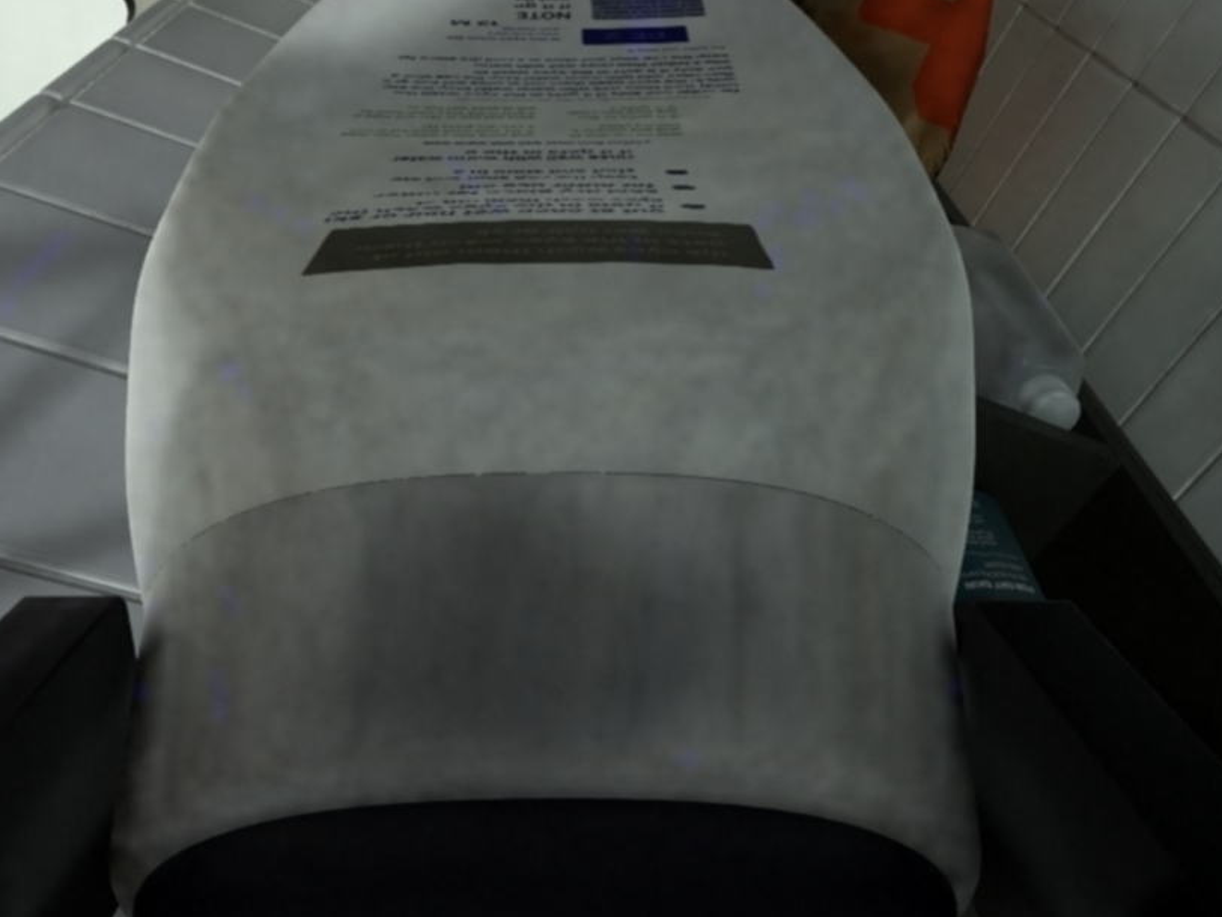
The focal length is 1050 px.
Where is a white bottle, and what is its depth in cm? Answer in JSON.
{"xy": [553, 298], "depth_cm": 9.3}
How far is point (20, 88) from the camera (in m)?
0.625
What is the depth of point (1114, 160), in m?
0.739
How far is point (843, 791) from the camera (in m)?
0.061
